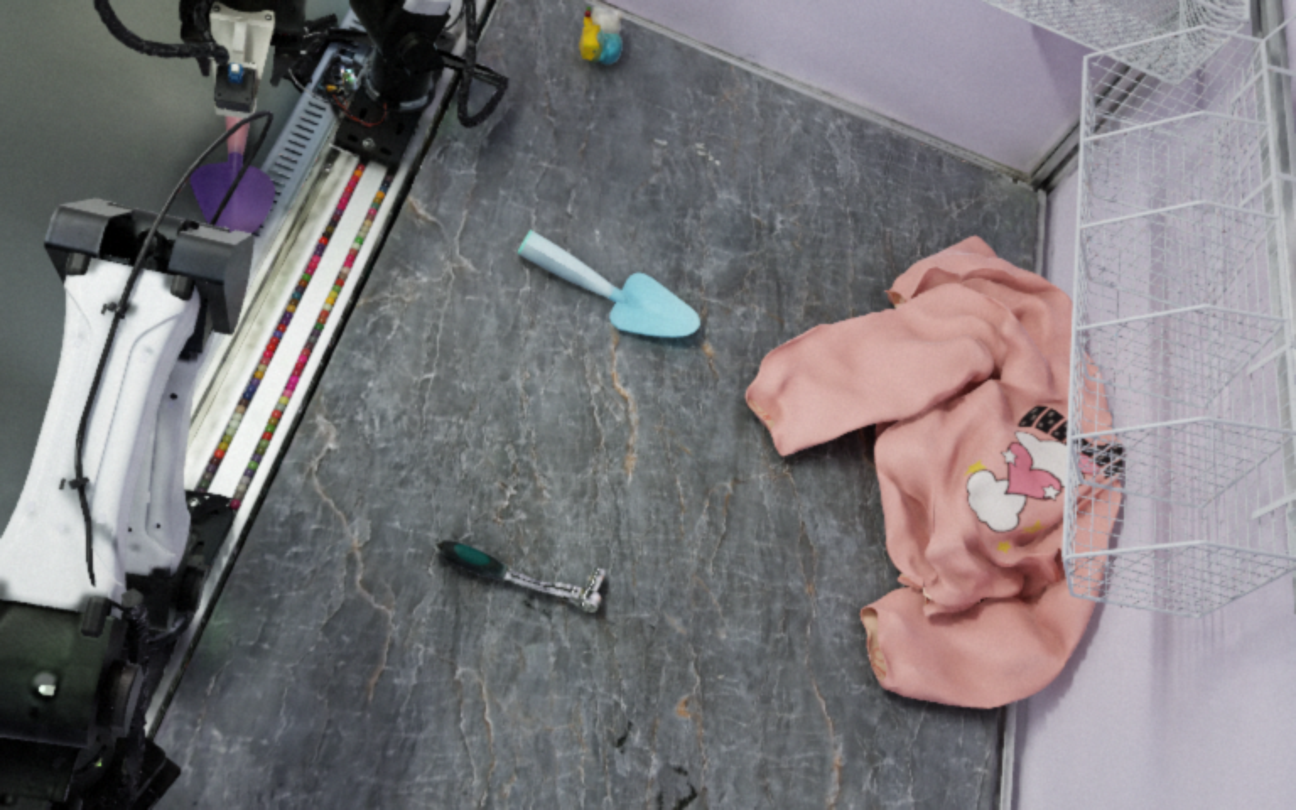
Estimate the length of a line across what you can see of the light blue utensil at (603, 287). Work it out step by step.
Real size: about 19.4 cm
Edges: (521, 246), (693, 332)
Size in pixels = sqrt((693 - 521)^2 + (332 - 246)^2) = 192 px
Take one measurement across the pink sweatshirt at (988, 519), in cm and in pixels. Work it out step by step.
Real size: about 40.8 cm
Edges: (888, 309), (1060, 671)
Size in pixels = sqrt((1060 - 888)^2 + (671 - 309)^2) = 401 px
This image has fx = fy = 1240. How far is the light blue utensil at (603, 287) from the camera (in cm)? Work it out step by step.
Distance = focal length * real size / size in pixels = 1240 * 19.4 / 192 = 125.3 cm
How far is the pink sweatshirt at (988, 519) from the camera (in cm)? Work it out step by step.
Distance = focal length * real size / size in pixels = 1240 * 40.8 / 401 = 126.2 cm
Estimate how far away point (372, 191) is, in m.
1.253
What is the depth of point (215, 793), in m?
0.937
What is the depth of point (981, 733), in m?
1.161
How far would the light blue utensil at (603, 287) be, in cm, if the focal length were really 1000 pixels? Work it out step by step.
Distance = focal length * real size / size in pixels = 1000 * 19.4 / 192 = 101.0 cm
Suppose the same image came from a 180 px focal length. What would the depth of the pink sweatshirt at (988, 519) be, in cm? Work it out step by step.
Distance = focal length * real size / size in pixels = 180 * 40.8 / 401 = 18.3 cm
